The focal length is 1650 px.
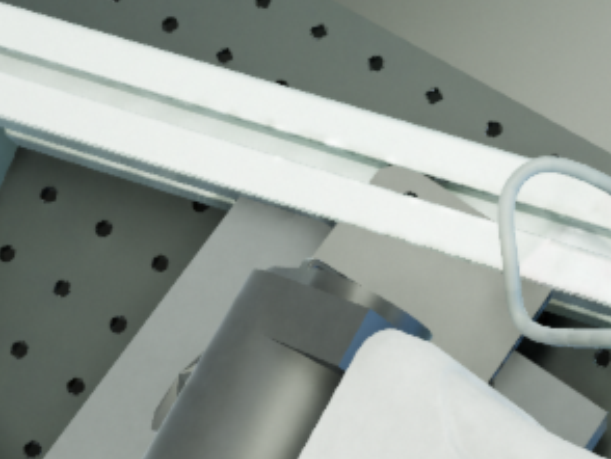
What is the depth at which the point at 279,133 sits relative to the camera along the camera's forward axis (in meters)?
0.563

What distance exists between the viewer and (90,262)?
1.943 feet

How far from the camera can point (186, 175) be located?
554 mm

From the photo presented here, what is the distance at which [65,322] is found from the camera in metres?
0.588

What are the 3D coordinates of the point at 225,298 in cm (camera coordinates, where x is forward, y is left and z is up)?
(54.5, 2.6, -2.2)

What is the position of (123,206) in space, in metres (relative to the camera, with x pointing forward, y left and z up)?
(0.596, 0.065, 0.008)

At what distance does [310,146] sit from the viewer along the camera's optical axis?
0.560m

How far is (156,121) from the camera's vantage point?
56.0 cm

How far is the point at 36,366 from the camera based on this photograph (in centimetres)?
58.5

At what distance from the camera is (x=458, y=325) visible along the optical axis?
0.524 m

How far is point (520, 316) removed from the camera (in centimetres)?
48.3

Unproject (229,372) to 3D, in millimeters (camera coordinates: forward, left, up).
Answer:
(397, 18, -34)
